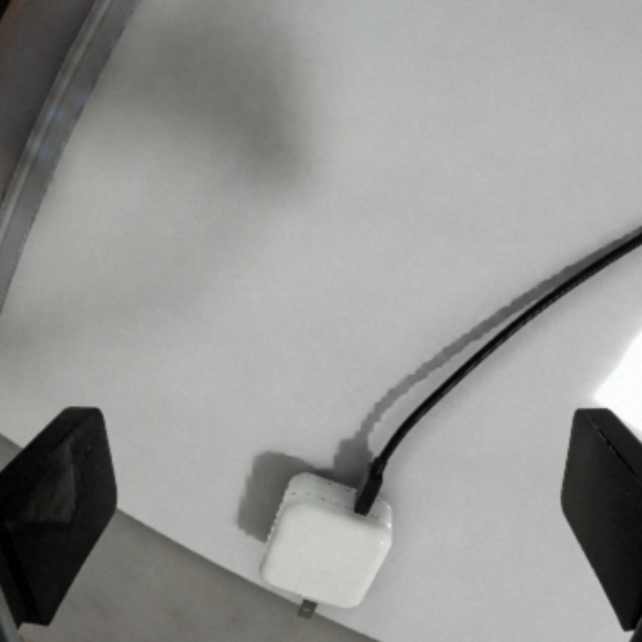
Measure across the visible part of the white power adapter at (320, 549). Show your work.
Actual size ≈ 4.5 cm
Edges: (271, 530), (377, 571)
Apparent size = sqrt((377 - 271)^2 + (571 - 530)^2) = 114 px
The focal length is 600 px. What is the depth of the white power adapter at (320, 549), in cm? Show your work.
Distance = focal length * actual size / apparent size = 600 * 4.5 / 114 = 23.7 cm
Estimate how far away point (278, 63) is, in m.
0.194
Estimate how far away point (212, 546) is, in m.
0.256
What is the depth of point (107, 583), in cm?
28.0
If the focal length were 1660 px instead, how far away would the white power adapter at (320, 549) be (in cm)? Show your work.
Distance = focal length * actual size / apparent size = 1660 * 4.5 / 114 = 65.5 cm
